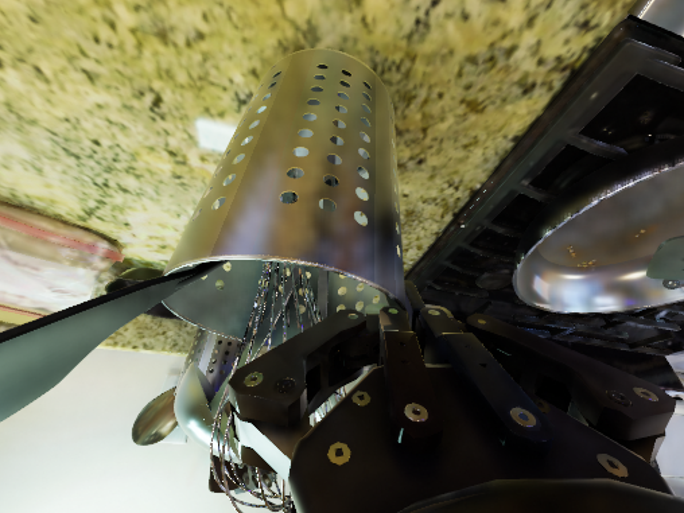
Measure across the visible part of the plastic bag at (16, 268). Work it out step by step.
Physical span: about 14.7 cm
Edge pixels: (8, 312), (28, 208)
Span in pixels = sqrt((28 - 8)^2 + (312 - 208)^2) = 106 px
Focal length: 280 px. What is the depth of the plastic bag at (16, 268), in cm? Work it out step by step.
Depth = focal length * physical span / span in pixels = 280 * 14.7 / 106 = 38.8 cm
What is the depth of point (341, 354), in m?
0.119
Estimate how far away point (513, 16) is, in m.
0.198
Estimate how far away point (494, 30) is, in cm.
20.4
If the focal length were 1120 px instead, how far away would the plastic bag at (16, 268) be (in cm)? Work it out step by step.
Depth = focal length * physical span / span in pixels = 1120 * 14.7 / 106 = 155.3 cm
